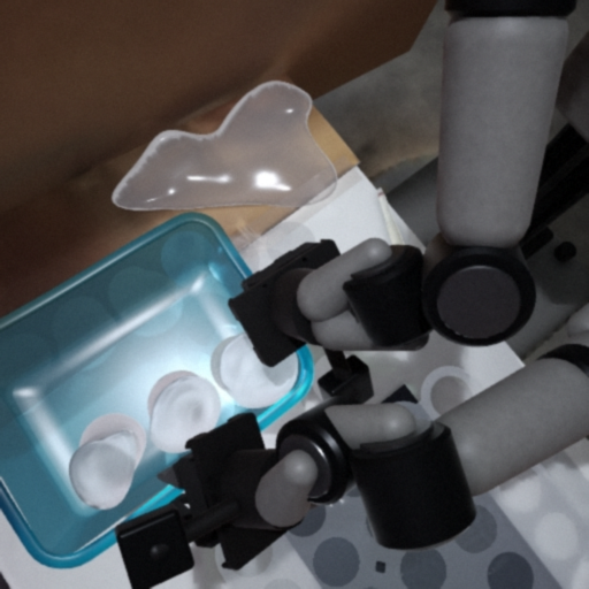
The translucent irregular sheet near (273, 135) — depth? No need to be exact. Approximately 76 centimeters
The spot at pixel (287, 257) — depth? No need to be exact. Approximately 51 centimeters
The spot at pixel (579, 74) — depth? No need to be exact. Approximately 67 centimeters
